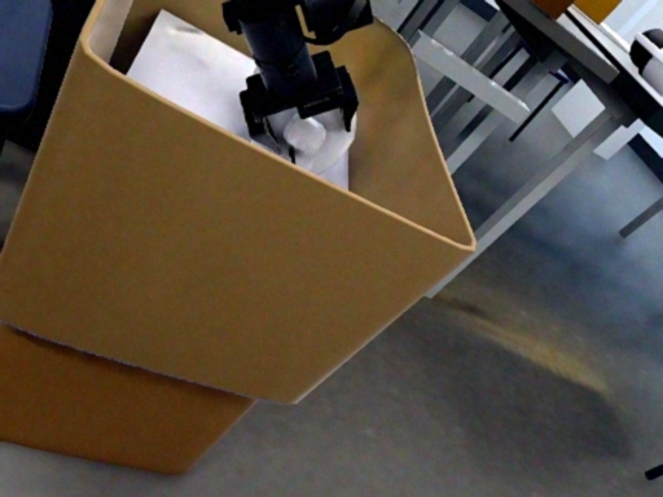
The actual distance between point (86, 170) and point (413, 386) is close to one hundred nine centimetres.
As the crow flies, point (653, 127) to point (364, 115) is sixty-eight centimetres.
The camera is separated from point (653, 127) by one hundred twenty-two centimetres.
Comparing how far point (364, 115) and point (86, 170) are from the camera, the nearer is point (86, 170).
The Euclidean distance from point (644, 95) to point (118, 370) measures one hundred seventeen centimetres.
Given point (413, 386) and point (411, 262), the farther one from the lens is point (413, 386).
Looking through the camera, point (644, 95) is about one hundred twenty-four centimetres away.
